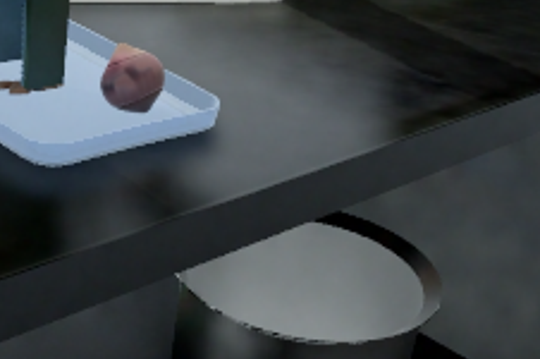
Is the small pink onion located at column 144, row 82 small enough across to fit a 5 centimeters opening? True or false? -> True.
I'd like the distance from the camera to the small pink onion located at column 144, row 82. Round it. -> 58 centimeters, roughly.
